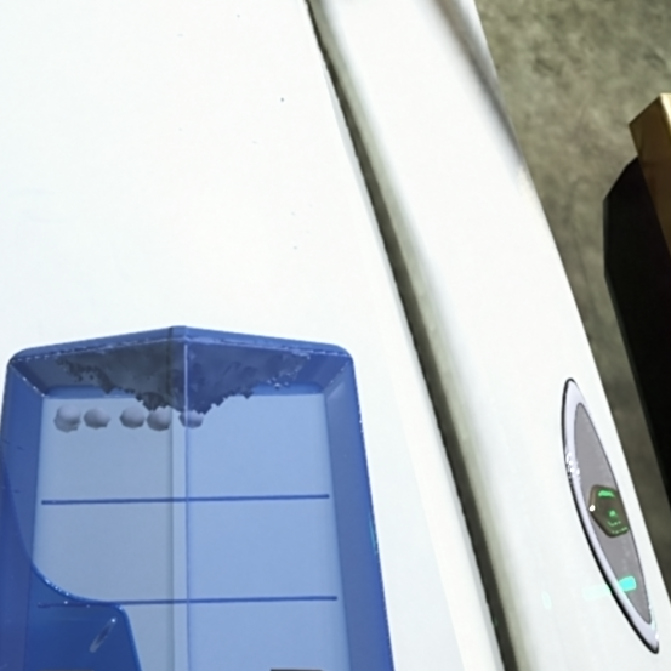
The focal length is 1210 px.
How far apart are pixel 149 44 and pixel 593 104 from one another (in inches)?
57.01

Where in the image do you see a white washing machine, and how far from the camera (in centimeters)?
(489,354), 40.5 centimeters

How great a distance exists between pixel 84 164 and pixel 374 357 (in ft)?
0.335

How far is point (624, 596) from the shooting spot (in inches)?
16.36

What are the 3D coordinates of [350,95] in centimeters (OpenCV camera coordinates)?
(0.5, -8.2, 41.1)

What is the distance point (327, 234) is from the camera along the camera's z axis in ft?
1.207

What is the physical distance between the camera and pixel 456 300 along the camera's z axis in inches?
15.58

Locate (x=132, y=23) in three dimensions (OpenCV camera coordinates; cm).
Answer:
(-6.3, -9.7, 36.7)

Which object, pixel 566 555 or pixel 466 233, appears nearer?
pixel 566 555

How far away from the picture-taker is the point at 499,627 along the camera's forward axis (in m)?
0.378

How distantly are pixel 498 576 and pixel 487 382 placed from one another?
6.0 cm

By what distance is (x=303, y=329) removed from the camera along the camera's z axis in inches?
13.78

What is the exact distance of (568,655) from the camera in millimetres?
373

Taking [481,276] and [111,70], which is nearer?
[111,70]

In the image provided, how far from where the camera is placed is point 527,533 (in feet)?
1.242

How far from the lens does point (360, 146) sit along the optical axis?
41.3 centimetres

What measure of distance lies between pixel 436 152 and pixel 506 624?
161 millimetres
